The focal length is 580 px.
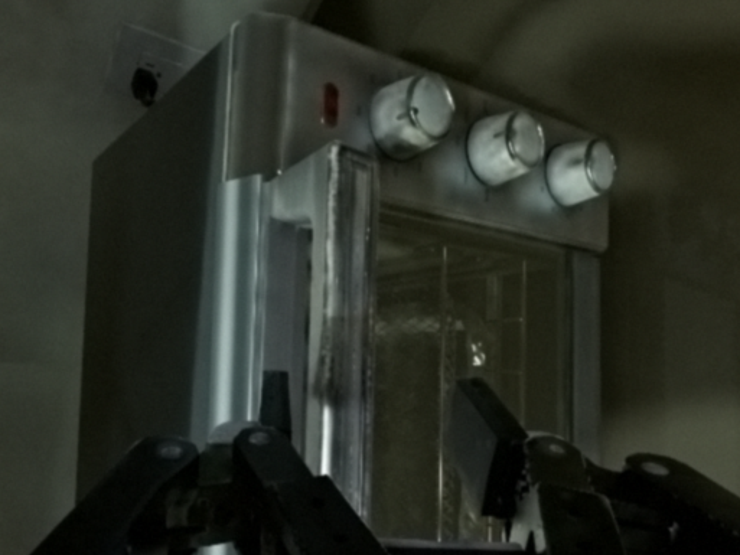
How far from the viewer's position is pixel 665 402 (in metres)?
0.393

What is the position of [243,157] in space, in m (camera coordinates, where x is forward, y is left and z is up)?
(0.266, 0.060, 0.053)

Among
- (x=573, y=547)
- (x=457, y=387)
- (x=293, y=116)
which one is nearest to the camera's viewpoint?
(x=573, y=547)

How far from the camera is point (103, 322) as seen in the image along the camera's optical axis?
38.2 centimetres

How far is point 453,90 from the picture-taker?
327 mm

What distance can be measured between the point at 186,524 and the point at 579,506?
7.3 centimetres

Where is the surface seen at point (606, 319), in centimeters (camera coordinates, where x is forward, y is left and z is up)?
(42.8, -15.5, -3.2)

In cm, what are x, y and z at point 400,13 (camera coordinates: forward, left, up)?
(58.5, -2.0, 24.0)

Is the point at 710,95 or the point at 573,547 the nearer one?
the point at 573,547

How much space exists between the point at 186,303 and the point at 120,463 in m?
0.197

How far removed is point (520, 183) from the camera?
0.353 metres

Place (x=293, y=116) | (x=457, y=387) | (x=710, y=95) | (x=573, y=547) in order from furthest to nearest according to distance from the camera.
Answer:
(x=710, y=95) > (x=293, y=116) > (x=457, y=387) > (x=573, y=547)

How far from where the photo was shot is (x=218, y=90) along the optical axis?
0.290 m

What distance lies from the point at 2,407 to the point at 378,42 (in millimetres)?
585

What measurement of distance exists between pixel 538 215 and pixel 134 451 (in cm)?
29.9

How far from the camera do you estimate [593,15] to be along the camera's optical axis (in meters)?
0.474

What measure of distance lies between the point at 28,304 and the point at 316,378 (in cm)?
57.5

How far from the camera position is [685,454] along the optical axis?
0.379 metres

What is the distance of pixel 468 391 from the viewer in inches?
6.21

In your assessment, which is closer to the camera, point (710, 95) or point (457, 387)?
point (457, 387)

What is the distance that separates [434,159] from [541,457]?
0.698 feet

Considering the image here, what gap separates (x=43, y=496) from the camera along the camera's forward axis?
0.576 meters
